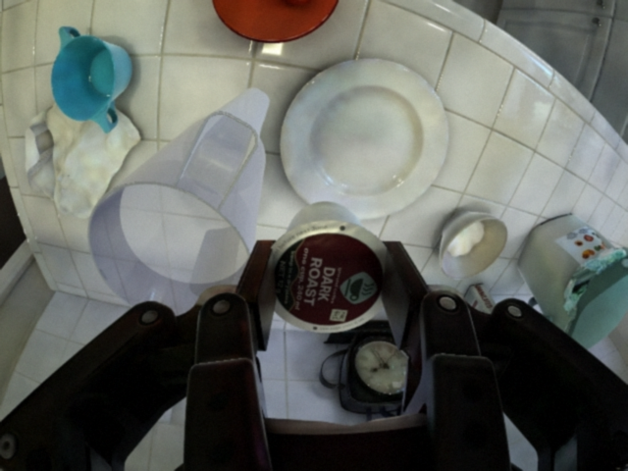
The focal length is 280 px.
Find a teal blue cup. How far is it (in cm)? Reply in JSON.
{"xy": [81, 86], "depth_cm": 23.4}
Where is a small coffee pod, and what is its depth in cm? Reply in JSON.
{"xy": [335, 258], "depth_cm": 9.9}
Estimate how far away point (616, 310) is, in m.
0.30
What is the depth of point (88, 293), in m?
0.47
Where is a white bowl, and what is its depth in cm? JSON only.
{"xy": [458, 248], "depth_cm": 44.0}
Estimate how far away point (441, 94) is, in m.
0.31
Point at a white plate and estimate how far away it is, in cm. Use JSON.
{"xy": [358, 134], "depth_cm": 32.8}
